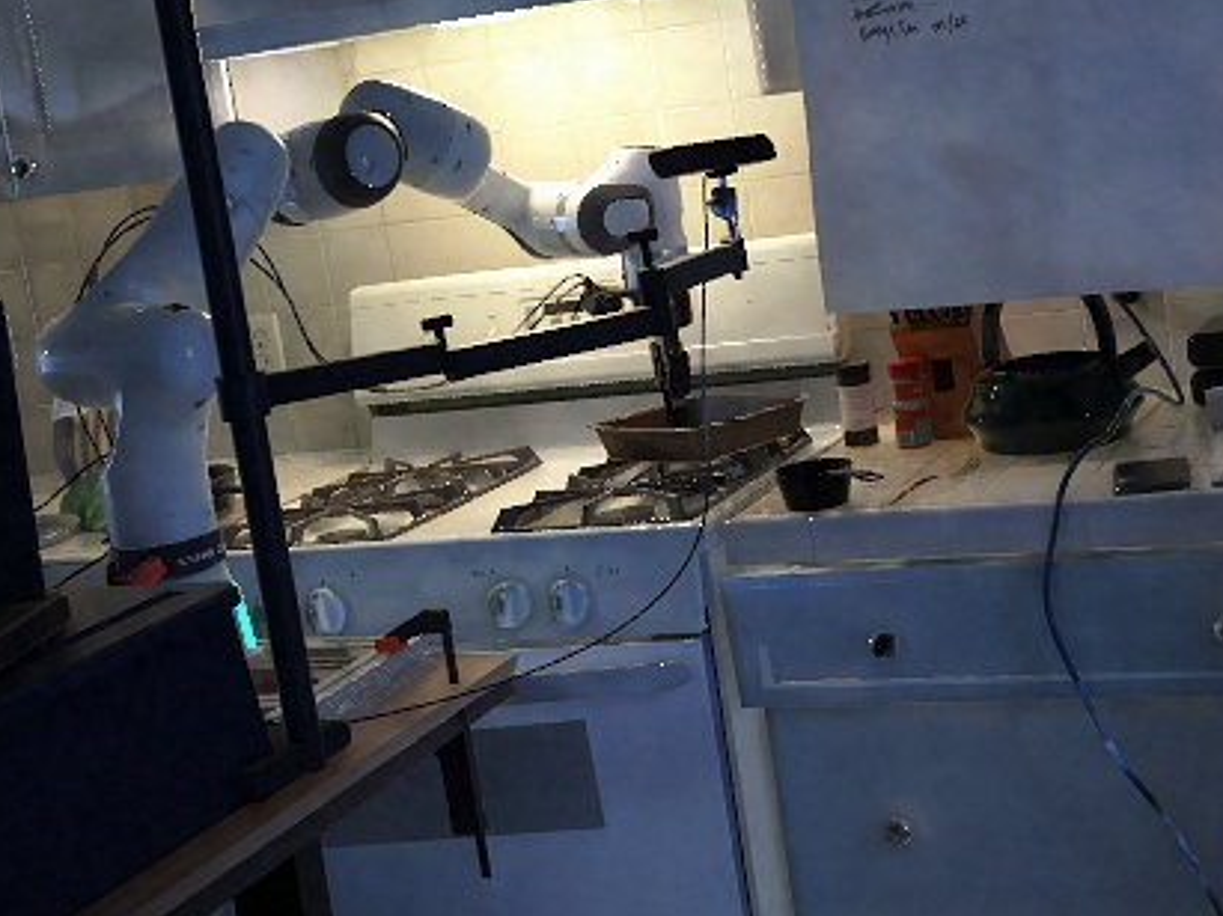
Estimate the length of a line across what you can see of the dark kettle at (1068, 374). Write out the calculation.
Actual size ≈ 19.9 cm
Edges: (973, 382), (1142, 369)
Size in the image = √((1142 - 973)² + (382 - 369)²) = 169 px
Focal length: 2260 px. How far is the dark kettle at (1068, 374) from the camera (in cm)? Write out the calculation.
Distance = focal length · actual size / size in the image = 2260 · 19.9 / 169 = 266.1 cm
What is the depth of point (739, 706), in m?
2.576
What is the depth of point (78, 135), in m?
3.148
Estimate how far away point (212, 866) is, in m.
1.895
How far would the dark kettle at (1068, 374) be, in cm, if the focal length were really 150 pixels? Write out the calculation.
Distance = focal length · actual size / size in the image = 150 · 19.9 / 169 = 17.7 cm
